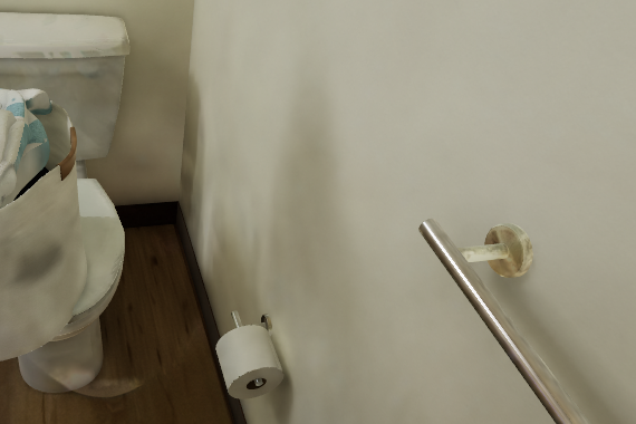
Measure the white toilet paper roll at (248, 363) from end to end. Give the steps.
Real span ~ 15.3 cm
Edges: (237, 328), (260, 396)
Span in the image = sqrt((260 - 237)**2 + (396 - 328)**2) = 72 px
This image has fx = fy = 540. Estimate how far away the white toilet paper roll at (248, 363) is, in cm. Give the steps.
Distance from the camera = focal length * real span / span in the image = 540 * 15.3 / 72 = 114.8 cm
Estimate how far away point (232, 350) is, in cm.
107.4
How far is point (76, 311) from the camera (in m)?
1.19
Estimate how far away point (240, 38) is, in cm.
117.4
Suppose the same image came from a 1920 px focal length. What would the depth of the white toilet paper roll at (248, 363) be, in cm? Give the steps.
Distance from the camera = focal length * real span / span in the image = 1920 * 15.3 / 72 = 408.0 cm
